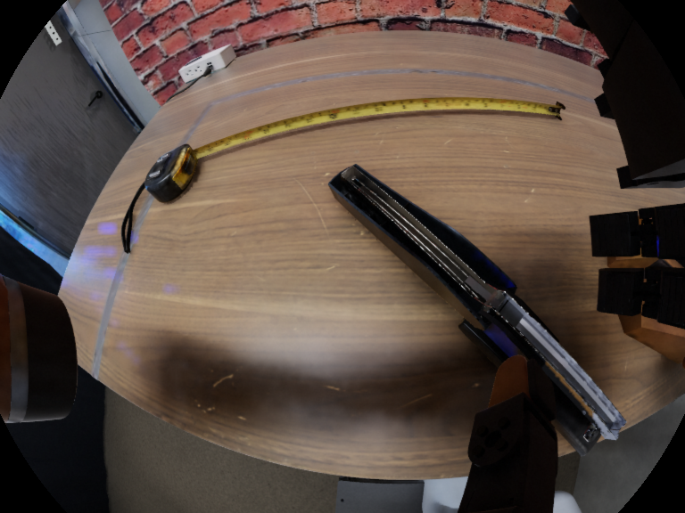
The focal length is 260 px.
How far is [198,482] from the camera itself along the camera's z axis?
762 millimetres

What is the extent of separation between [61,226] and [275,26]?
60.82 inches

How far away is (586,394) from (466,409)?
83 mm

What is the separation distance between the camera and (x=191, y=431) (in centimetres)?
14.5

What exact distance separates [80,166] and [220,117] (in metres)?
1.557

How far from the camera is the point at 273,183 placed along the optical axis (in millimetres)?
239

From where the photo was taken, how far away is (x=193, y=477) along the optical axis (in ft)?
2.536

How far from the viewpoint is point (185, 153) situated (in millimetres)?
254

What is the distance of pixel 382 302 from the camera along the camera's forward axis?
0.564 ft

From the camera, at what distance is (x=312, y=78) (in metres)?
0.338

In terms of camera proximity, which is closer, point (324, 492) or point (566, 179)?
point (566, 179)

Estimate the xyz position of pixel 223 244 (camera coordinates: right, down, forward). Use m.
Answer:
(-0.107, -0.011, 0.216)

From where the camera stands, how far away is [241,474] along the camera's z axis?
783mm

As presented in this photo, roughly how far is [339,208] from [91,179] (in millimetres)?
1823

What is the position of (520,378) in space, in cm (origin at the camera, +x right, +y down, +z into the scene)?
(6.7, 4.6, 7.5)

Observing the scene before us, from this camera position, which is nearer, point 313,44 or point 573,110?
point 573,110

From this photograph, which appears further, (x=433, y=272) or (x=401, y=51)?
(x=401, y=51)
